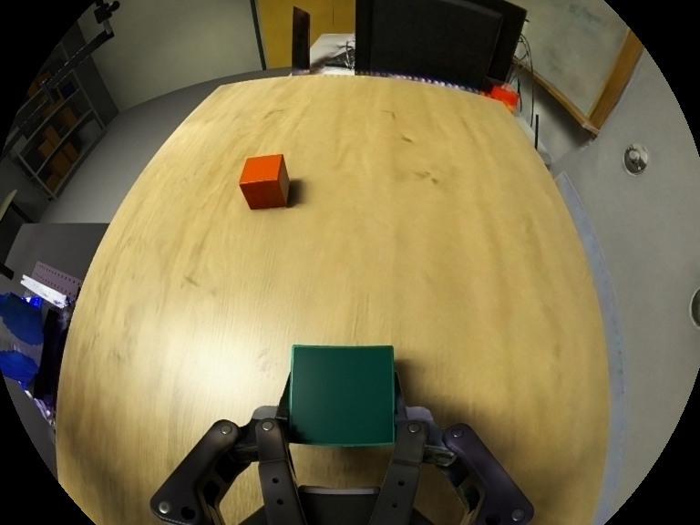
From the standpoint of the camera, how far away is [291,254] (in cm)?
21.8

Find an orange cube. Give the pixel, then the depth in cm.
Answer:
(262,190), 21.9 cm

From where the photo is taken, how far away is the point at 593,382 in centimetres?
15.1

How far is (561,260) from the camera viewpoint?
218 millimetres

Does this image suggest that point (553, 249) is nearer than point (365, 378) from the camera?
No

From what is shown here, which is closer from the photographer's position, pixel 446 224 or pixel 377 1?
pixel 446 224

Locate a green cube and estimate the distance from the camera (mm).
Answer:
(362, 384), 109 mm

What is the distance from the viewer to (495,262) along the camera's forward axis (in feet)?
0.708

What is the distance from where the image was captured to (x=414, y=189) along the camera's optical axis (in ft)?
0.845

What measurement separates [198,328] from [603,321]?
808 mm

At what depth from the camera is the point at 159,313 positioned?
7.41 inches

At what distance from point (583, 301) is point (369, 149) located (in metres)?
0.316

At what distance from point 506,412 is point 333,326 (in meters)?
0.162

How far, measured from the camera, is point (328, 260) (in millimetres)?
216

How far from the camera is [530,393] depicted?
0.156m

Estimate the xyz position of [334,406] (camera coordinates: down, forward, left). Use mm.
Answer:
(67, 104, 7)

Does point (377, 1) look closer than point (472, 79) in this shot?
Yes

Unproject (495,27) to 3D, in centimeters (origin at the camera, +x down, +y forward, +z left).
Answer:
(-61.8, 37.3, -38.3)

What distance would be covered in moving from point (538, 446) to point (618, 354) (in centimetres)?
51.6
